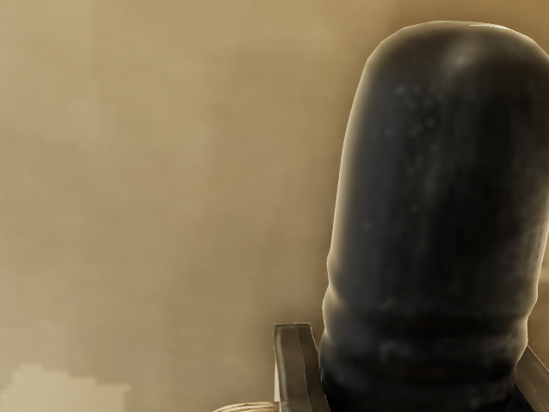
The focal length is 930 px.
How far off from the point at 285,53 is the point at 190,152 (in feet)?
0.086

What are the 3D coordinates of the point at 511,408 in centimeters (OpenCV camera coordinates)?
(3.7, 3.2, 14.7)

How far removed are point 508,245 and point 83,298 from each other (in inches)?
3.62

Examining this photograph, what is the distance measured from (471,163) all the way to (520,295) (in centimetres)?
2.3

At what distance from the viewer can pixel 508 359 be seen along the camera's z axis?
138 millimetres

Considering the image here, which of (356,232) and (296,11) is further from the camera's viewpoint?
(296,11)

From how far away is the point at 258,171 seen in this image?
18.1 cm

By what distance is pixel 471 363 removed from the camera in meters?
0.136

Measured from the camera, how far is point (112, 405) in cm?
19.2

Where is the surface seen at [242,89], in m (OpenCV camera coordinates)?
(-0.006, -0.022, 0.177)

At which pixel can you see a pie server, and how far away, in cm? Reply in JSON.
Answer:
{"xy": [447, 380], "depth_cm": 13.8}

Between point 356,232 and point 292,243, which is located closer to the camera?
point 356,232

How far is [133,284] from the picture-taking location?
0.186m

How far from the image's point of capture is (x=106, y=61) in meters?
0.175

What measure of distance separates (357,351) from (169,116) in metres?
0.065

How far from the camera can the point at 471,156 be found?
0.407 feet

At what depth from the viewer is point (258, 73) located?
17.6cm
